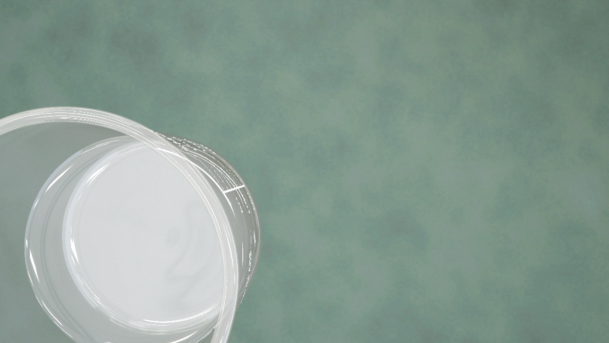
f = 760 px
What's the spatial distance between point (445, 13) and point (490, 227) in centimetres? Answer: 7.1 cm
How far is point (333, 99) from point (548, 239) in centimetres? Answer: 8.3 cm
Give me the depth of point (333, 99). I need it in centimetres. Answer: 24.5 cm
Guess how far point (548, 239) is from the lens. I need it in centimetres. Answer: 24.4 cm
